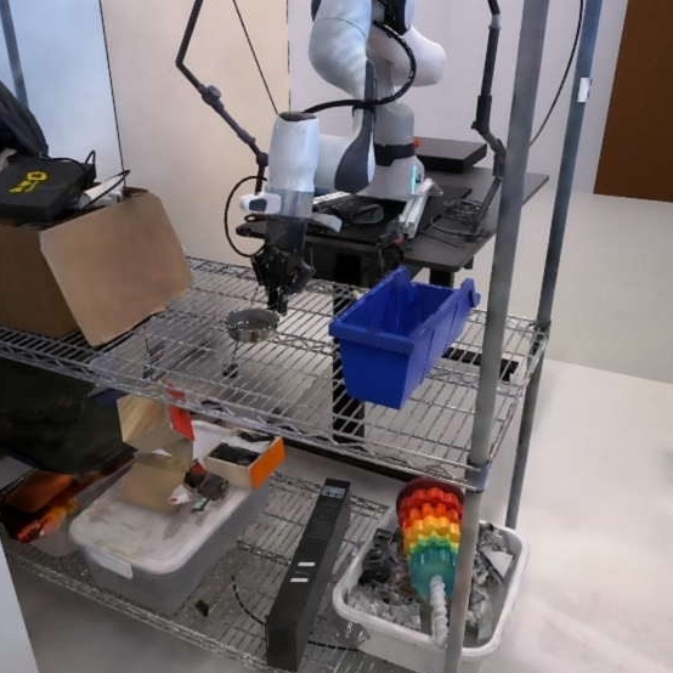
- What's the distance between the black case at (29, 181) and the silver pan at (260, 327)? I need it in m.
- My estimate is 0.53 metres.
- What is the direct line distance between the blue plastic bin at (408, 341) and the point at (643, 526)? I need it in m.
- Looks like 1.26 metres.
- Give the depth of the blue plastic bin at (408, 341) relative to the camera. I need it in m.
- Close to 0.99 metres.
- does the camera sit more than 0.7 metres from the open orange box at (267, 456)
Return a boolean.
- True
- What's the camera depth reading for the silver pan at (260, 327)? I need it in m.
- 1.28 metres, roughly.
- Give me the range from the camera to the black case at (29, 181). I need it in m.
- Close to 1.31 metres.
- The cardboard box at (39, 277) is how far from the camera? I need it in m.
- Depth: 1.24 metres.
